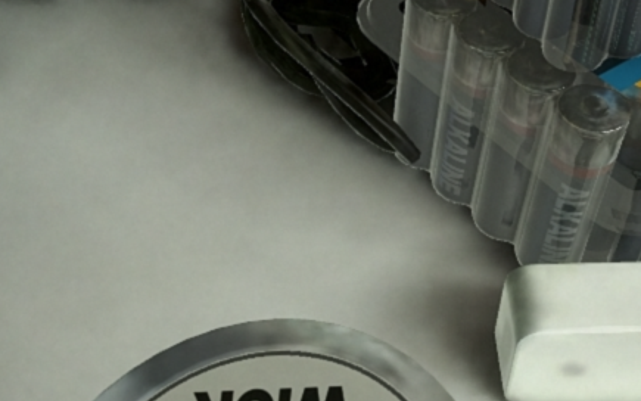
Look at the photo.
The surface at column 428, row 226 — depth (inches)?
I'd say 10.6 in.

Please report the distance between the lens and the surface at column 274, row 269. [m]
About 0.260 m.

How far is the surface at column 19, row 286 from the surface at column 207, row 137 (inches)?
Looks like 2.3 in.

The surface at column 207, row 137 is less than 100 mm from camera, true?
Nope

